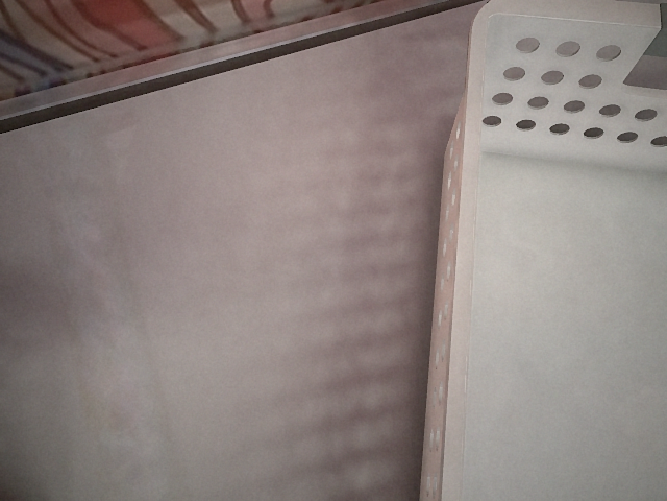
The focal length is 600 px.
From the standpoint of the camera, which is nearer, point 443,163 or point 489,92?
point 489,92

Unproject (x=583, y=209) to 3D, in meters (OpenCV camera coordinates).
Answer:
(0.113, -0.019, 0.273)

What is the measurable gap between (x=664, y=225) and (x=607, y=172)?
0.112 feet

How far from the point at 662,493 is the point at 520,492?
5.5 cm

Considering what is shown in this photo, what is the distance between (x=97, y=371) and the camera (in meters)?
0.245

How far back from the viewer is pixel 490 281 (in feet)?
0.854

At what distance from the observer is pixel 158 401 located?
0.793 ft

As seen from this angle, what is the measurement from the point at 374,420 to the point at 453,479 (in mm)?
88

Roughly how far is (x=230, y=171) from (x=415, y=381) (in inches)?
4.87

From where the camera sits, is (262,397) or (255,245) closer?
(262,397)

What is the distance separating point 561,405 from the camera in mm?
244

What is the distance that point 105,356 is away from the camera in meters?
0.247

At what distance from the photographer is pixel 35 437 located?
23.6 centimetres

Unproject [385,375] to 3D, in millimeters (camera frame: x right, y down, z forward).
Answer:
(21, 51, 248)

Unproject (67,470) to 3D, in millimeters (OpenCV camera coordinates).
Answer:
(-102, 84, 232)

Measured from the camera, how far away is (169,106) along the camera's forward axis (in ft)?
0.941

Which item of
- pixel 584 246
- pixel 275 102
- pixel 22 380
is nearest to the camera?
pixel 22 380

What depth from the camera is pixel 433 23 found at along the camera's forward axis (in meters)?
0.308

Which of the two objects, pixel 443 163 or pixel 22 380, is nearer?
pixel 22 380

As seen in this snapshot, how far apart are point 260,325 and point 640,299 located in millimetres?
163

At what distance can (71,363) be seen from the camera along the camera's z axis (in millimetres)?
246

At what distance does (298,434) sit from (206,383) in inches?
1.67

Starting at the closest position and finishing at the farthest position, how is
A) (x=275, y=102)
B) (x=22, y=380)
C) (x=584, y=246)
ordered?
1. (x=22, y=380)
2. (x=584, y=246)
3. (x=275, y=102)
